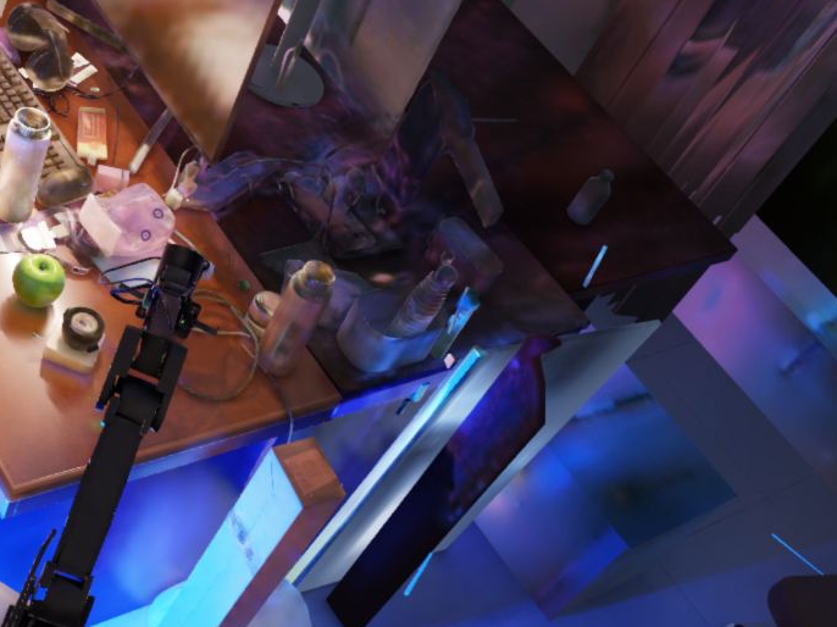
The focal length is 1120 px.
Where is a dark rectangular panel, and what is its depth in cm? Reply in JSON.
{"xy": [427, 509], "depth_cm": 224.7}
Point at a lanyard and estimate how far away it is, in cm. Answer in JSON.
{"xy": [78, 245], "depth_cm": 188.5}
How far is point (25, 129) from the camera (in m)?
1.736
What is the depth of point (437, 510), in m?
2.226
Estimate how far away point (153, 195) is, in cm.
191.5
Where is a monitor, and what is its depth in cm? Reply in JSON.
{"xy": [195, 39], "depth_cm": 190.6}
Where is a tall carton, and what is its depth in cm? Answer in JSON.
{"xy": [233, 567], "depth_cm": 190.4}
